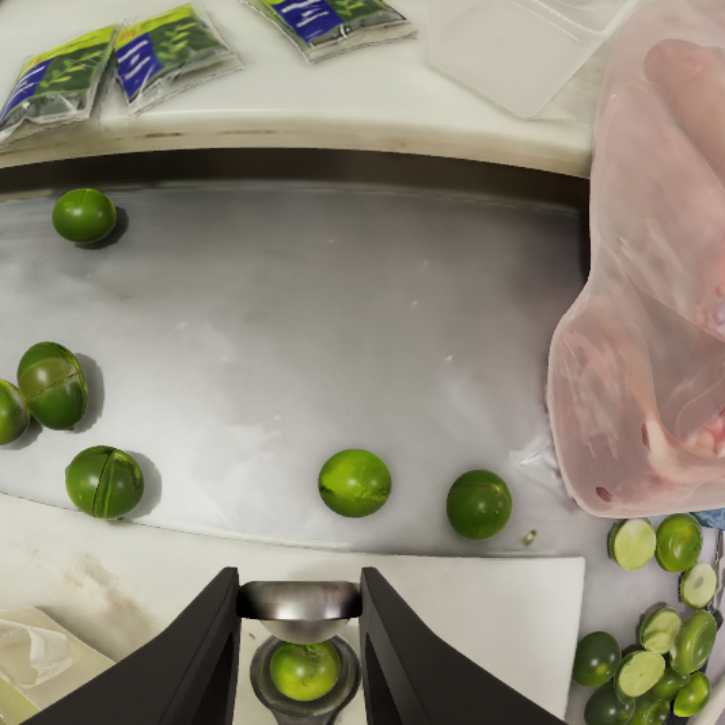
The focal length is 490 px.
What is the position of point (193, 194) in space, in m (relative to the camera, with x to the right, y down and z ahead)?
(-0.143, -0.146, 0.391)

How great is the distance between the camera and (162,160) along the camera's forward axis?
40.0 cm

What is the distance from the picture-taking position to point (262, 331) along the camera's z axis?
35.9 cm

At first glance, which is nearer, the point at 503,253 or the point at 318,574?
the point at 318,574

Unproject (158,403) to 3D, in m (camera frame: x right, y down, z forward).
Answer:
(-0.147, 0.030, 0.334)

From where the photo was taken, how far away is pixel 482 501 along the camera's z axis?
1.021ft

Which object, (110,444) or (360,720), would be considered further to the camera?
(110,444)

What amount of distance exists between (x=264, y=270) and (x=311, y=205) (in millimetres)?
73

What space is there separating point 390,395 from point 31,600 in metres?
0.306

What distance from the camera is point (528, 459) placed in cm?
35.1

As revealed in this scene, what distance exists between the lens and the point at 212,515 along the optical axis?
1.033ft

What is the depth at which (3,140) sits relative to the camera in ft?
0.894

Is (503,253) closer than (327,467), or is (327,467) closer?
(327,467)

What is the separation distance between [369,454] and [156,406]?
0.156 m

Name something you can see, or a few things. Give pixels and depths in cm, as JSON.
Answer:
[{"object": "halved lime", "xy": [657, 637], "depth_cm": 29.4}, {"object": "empty clear plastic container", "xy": [511, 2], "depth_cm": 25.2}, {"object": "silver metal citrus squeezer", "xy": [300, 720], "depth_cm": 24.7}]

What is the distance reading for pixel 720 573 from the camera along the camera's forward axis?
0.331m

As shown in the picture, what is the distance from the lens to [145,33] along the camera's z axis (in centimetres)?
29.6

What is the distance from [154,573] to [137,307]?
0.660 feet
